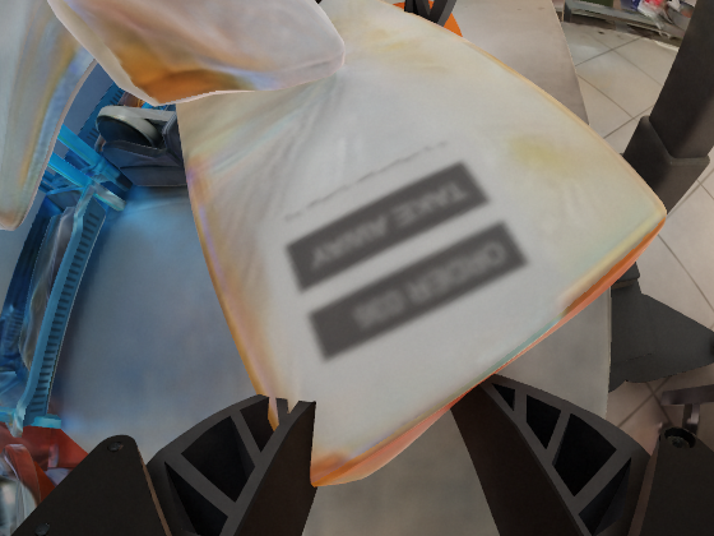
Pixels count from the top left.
Out of the spot at pixel [203, 230] and the blue plastic basket rack at [17, 411], the one further from the camera is the blue plastic basket rack at [17, 411].
A straight line from the spot at pixel [705, 78] to the white takeaway package at [390, 232] would be 558 mm long.
In camera coordinates, the spot at pixel [497, 155] has a depth of 81 mm.
In this image, the depth of the spot at pixel [407, 356] is roughly 71 mm.
Of the spot at pixel [508, 133] and the spot at pixel [151, 153], nearest the camera position is the spot at pixel [508, 133].
Of the white takeaway package at [390, 232] and the spot at pixel [661, 121], the lower depth value goes to the white takeaway package at [390, 232].
In camera coordinates, the spot at pixel [705, 78] has a depth of 258 mm.
